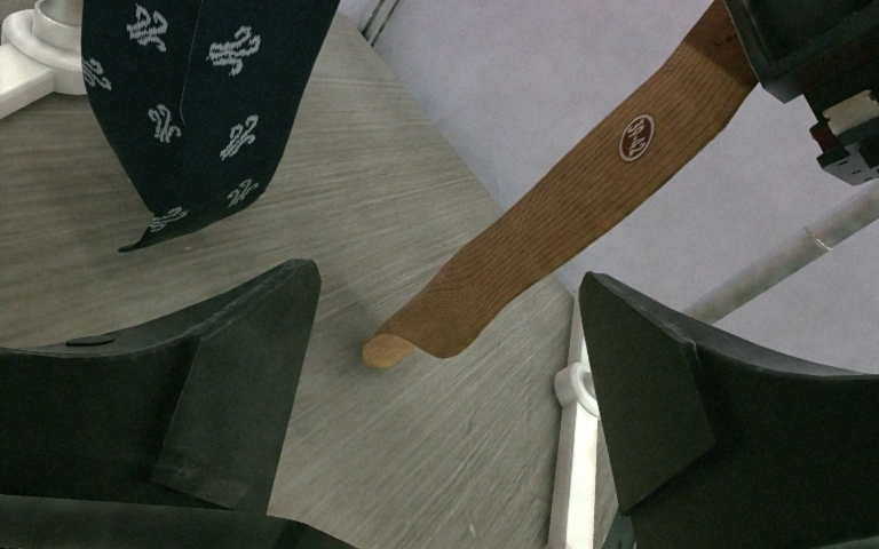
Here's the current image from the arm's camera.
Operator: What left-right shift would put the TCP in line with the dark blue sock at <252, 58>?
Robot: 0.081 m left, roughly.
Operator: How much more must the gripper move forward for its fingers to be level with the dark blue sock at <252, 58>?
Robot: Estimated 0.090 m.
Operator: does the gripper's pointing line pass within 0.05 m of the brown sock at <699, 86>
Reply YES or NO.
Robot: NO.
